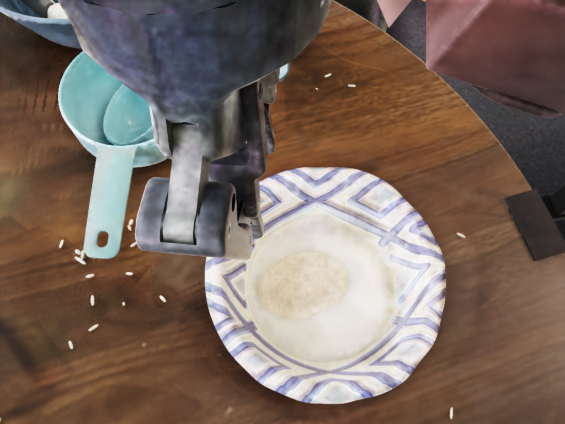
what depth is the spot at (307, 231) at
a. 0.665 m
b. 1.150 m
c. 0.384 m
c.
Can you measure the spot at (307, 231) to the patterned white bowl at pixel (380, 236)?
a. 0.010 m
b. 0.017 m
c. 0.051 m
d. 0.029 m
c.
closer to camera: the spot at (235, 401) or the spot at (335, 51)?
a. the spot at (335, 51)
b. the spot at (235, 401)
b.
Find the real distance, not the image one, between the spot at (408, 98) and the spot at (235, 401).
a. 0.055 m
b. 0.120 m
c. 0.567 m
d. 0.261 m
d.
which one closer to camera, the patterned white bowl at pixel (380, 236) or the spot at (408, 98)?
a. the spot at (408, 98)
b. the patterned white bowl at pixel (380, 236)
b.
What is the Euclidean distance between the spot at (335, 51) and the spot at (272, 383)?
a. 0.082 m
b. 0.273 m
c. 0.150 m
b.
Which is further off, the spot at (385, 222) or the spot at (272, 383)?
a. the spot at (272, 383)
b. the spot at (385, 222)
b.
